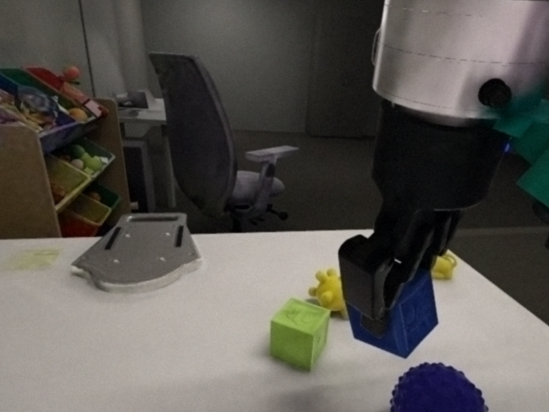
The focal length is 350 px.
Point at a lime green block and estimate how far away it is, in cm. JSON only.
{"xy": [308, 332], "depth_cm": 38.6}
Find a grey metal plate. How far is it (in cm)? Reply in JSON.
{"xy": [136, 259], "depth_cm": 57.0}
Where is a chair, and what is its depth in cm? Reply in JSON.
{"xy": [201, 172], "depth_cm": 144.7}
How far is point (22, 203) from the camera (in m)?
0.917
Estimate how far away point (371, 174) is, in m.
0.221
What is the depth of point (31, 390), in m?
0.355
